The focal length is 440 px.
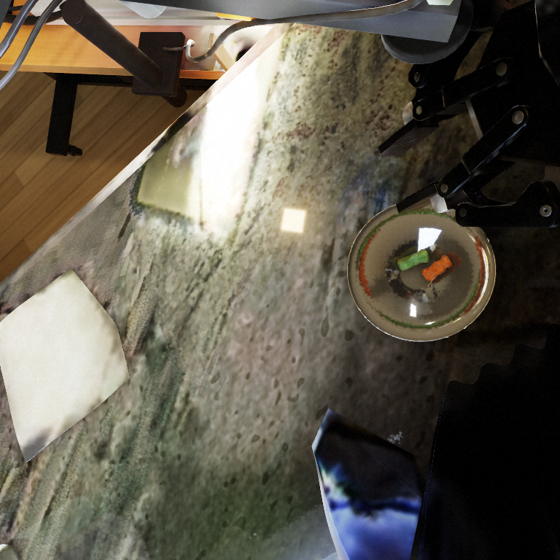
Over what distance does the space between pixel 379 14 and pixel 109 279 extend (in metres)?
0.444

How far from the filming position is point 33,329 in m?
0.558

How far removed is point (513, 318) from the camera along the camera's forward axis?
406 millimetres

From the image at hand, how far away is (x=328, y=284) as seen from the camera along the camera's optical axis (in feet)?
1.493

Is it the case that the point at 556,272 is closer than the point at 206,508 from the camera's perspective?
Yes

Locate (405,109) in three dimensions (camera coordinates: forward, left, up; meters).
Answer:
(0.283, -0.081, 0.111)

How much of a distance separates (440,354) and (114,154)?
1.511 m

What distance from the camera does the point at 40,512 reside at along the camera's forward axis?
1.812 feet

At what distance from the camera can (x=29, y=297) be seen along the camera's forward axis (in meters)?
0.564

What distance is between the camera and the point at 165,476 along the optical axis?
0.504 m

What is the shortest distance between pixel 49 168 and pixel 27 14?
47.68 inches

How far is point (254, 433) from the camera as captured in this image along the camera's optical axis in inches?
18.70

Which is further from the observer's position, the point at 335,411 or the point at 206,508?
the point at 206,508

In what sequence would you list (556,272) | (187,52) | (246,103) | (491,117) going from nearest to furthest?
(491,117), (187,52), (556,272), (246,103)

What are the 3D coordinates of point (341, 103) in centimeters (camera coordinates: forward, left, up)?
(45.5, -6.4, 18.4)

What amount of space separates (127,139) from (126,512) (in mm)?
1387

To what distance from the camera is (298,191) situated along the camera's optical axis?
46.6cm

